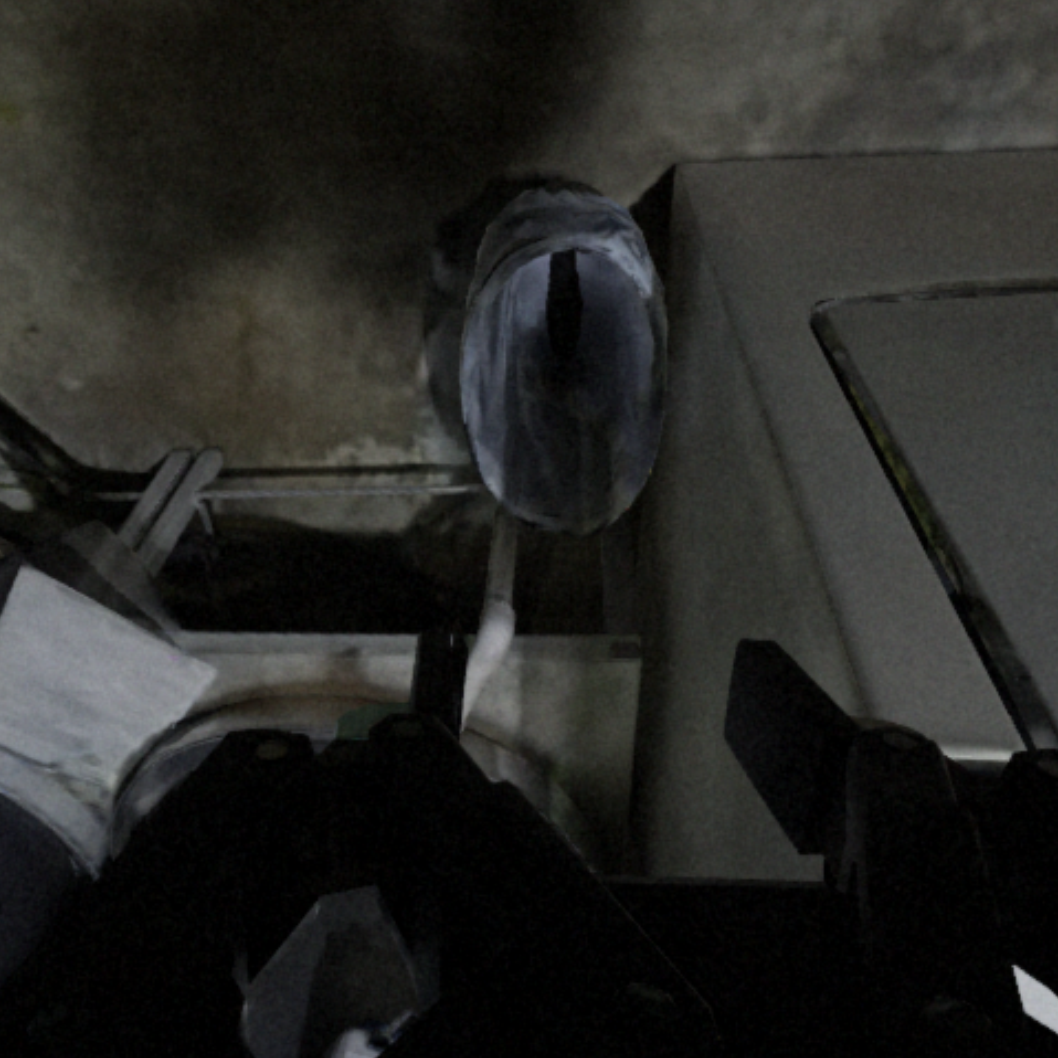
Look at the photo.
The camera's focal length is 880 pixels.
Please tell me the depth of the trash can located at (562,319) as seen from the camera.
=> Seen from the camera, the trash can located at (562,319) lies at a depth of 103.8 cm.
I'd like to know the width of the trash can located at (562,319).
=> The width across the trash can located at (562,319) works out to 18.8 cm.
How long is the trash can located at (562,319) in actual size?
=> From one end to the other, the trash can located at (562,319) is roughly 33.7 cm.
